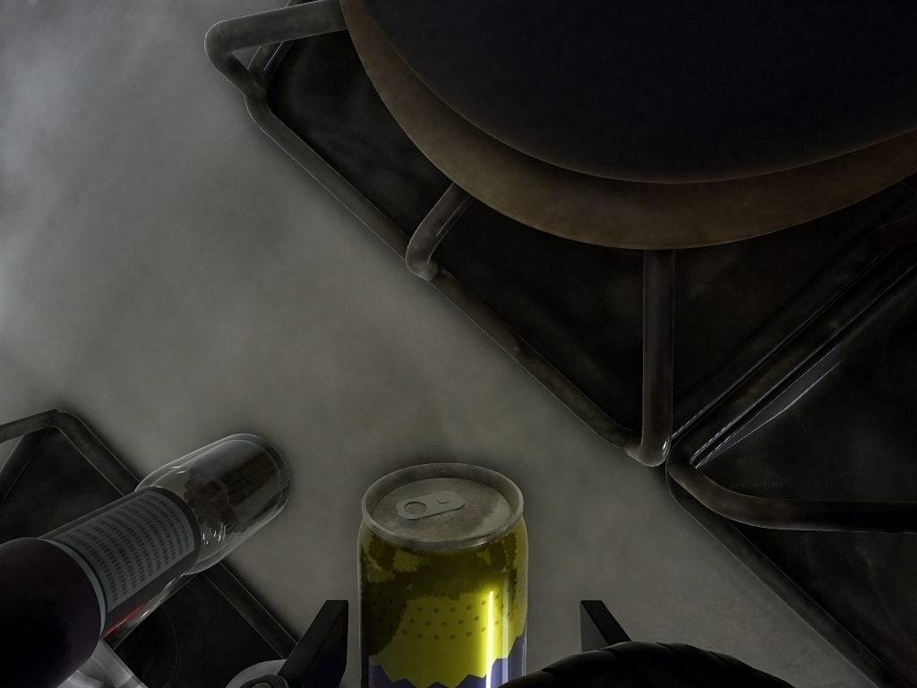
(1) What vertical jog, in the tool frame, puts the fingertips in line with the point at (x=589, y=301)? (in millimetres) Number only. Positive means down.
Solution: -113
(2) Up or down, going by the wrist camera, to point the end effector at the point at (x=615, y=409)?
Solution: up
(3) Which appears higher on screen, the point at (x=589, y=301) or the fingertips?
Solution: the point at (x=589, y=301)
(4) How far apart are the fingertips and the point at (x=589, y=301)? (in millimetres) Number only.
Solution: 124
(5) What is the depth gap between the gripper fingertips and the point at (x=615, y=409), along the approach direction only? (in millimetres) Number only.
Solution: 5
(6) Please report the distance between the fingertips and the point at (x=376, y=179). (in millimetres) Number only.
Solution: 167
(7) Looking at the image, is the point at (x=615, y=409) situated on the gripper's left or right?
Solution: right
